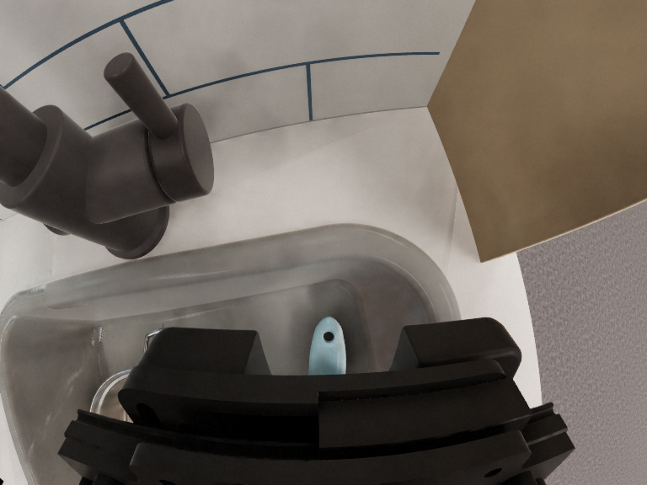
> From the camera's point of view, how much farther is the slotted spatula at [323, 362] than the tap lever at [181, 124]? [centimeters]
The difference in camera distance, the slotted spatula at [323, 362] minus the tap lever at [181, 124], is 7.5 cm.
> camera distance: point [154, 55] less than point [399, 395]? Answer yes or no.
no
> From the camera's point of view, which is nearer: point [111, 380] or point [511, 471]?
Of point [111, 380] and point [511, 471], the lower depth value goes to point [511, 471].
> How far into the scene is point [635, 312], counting from the camera? [centimeters]
The camera is separated from point [635, 312] by 72.0 cm.
> Using depth, how far is point [154, 55] from the tap lever at [181, 124]? [centimeters]
Between point [154, 55] and the tap lever at [181, 124], the distance is 2.9 cm.
> Please estimate how far the slotted spatula at [323, 362] lies from point [635, 312]. [centimeters]
Between the slotted spatula at [323, 362] and point [635, 312], the distance is 130.8 cm.
